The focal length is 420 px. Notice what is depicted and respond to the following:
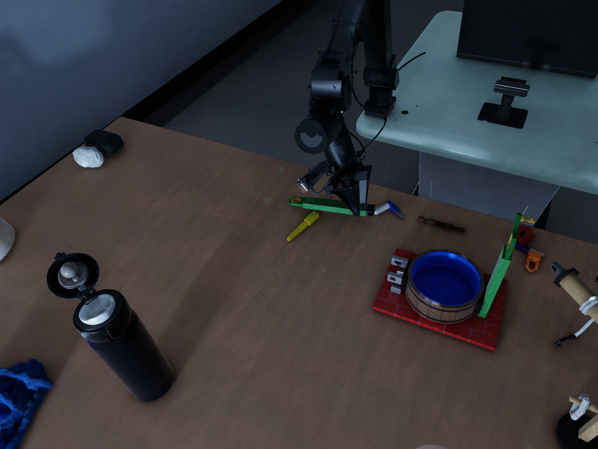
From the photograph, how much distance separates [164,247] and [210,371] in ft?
0.980

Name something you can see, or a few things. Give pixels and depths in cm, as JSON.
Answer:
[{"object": "small black case", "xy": [100, 141], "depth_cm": 108.3}, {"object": "green post", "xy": [327, 204], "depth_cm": 85.4}, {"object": "vat", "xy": [427, 295], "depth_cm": 72.1}, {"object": "black insulated bottle", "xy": [144, 365], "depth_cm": 58.0}, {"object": "wooden cylinder", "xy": [571, 283], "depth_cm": 62.6}]

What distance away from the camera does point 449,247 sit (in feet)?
2.642

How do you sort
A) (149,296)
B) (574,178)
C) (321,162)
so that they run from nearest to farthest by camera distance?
(149,296), (321,162), (574,178)

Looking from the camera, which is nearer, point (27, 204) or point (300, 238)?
point (300, 238)

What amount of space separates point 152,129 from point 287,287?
671 mm

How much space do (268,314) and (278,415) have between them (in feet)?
0.559

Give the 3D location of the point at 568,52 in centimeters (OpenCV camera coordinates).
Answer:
(72.9, -46.3, 114.4)

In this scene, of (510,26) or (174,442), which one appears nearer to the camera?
(174,442)

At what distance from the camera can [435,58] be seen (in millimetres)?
1320

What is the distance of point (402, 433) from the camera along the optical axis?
1.922 ft

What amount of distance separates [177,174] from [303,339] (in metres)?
0.544

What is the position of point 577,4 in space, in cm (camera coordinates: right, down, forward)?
(68.2, -53.8, 103.5)

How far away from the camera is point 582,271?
74.6 centimetres

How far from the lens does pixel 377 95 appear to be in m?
1.085

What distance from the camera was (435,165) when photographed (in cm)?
126.3

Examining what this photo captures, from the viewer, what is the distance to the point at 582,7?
103.6 centimetres

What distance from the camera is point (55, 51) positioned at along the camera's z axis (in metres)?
2.052
